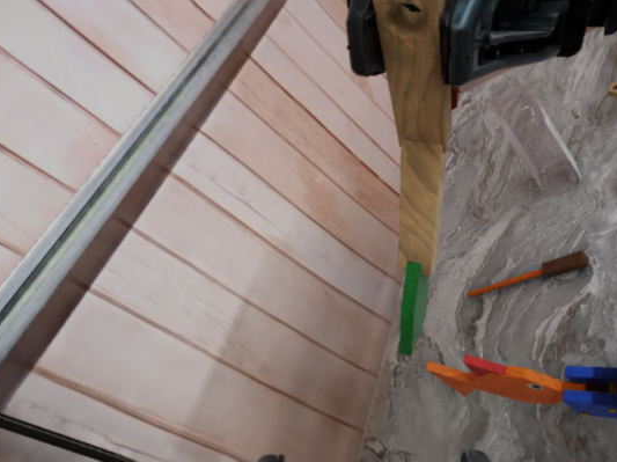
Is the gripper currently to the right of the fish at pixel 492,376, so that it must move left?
No.
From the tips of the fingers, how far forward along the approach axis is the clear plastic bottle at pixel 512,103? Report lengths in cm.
41.0
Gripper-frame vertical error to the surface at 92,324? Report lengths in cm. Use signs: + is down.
15.7
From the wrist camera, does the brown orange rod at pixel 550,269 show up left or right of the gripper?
right
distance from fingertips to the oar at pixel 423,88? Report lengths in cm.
9.0
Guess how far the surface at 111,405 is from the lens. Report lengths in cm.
38.4
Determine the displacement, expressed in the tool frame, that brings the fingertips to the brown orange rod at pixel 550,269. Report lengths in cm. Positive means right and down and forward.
18.9, 14.6, 33.8
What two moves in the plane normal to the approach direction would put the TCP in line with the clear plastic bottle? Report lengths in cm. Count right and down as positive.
14.7, -0.5
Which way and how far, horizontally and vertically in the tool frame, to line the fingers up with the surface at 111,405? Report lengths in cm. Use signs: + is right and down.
-21.5, 21.7
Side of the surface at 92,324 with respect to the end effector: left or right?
left
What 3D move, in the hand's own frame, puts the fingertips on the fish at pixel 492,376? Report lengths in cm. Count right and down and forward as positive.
9.7, 15.8, 19.7
